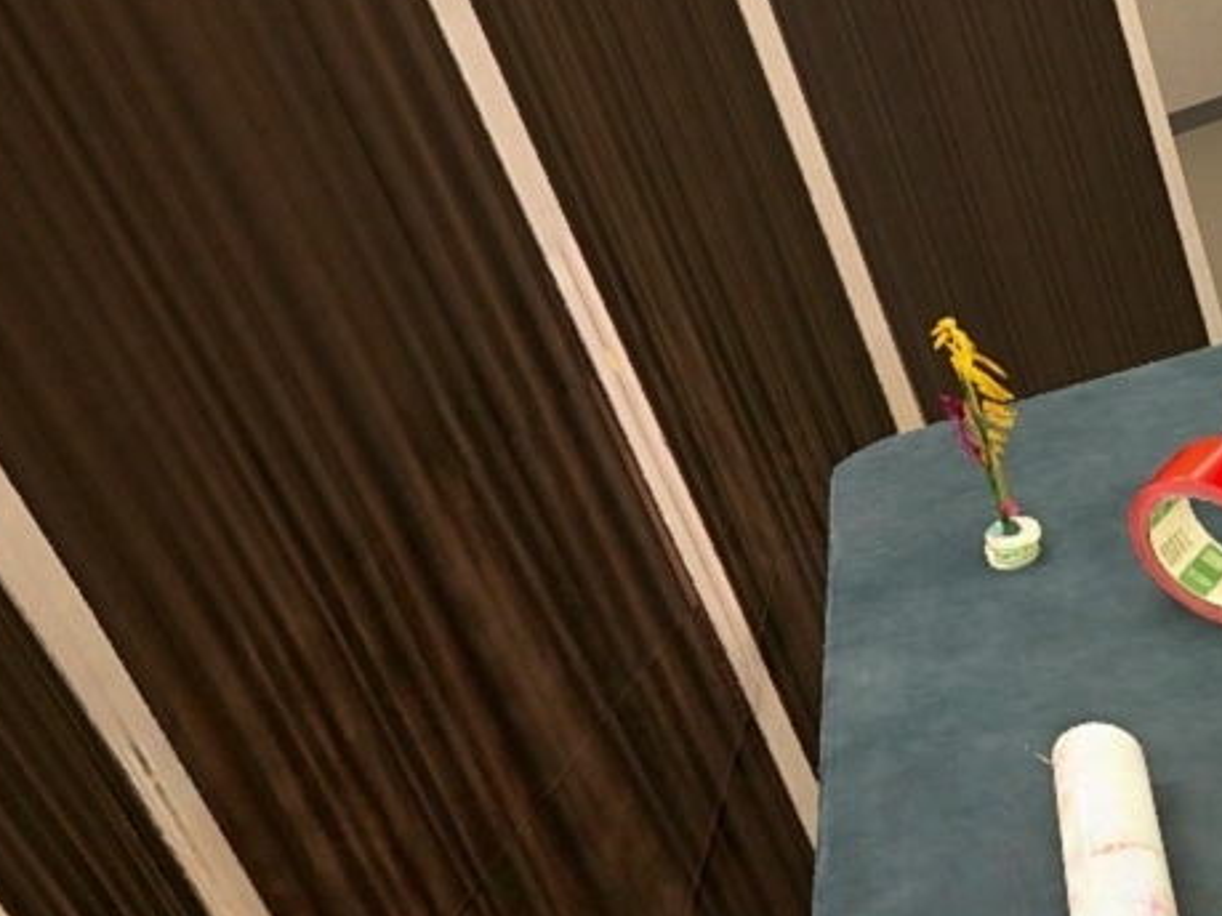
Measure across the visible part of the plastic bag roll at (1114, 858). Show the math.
Actual size ≈ 4.4 cm
Endpoints: (1065, 869), (1162, 849)
Size in pixels = √((1162 - 1065)² + (869 - 849)²) = 99 px
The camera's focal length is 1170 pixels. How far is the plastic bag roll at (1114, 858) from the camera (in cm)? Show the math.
Depth = focal length × actual size / size in pixels = 1170 × 4.4 / 99 = 52.0 cm
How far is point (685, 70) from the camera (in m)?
1.25
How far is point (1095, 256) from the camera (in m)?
1.60
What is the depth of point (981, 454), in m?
0.80
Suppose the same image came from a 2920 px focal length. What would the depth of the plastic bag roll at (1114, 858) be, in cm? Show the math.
Depth = focal length × actual size / size in pixels = 2920 × 4.4 / 99 = 129.8 cm
